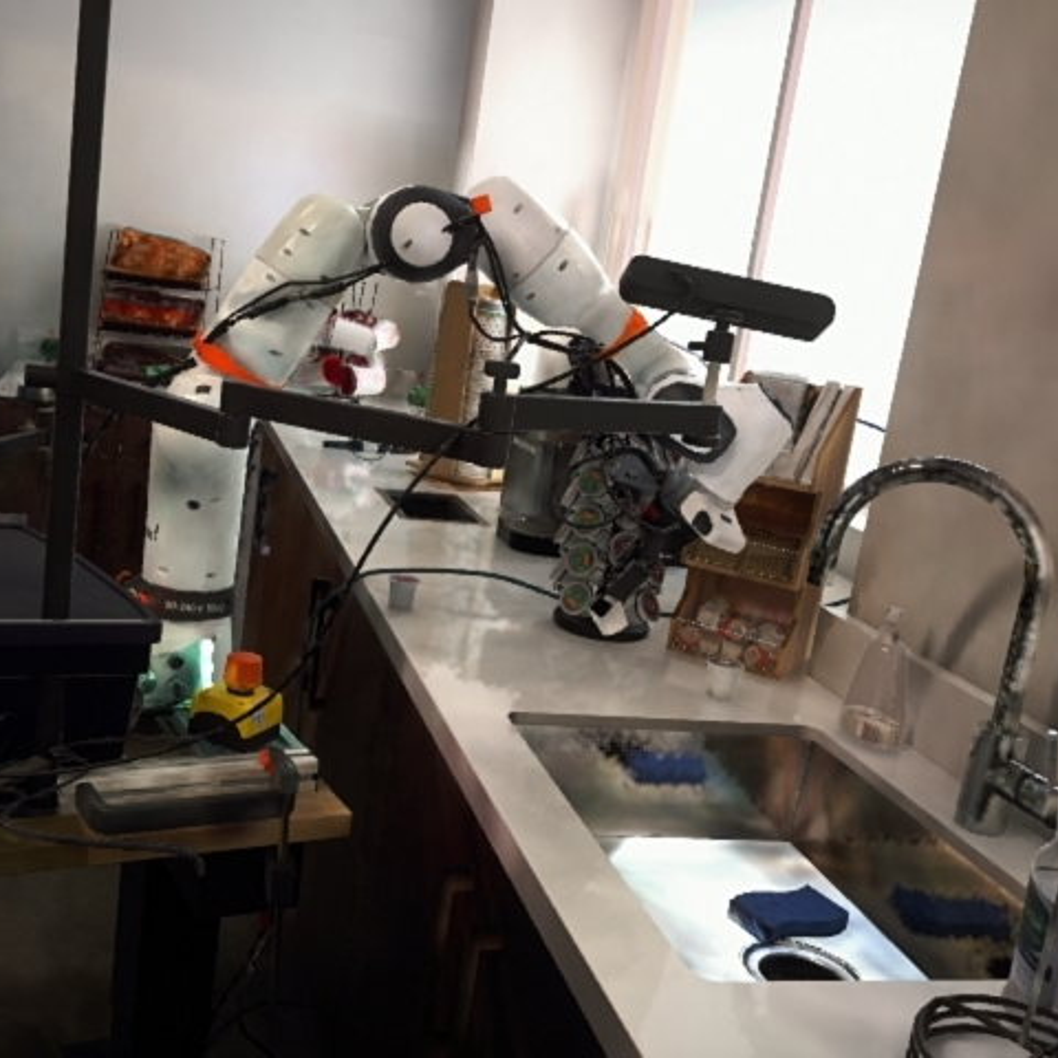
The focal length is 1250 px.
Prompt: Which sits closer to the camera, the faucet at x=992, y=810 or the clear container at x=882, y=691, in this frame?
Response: faucet

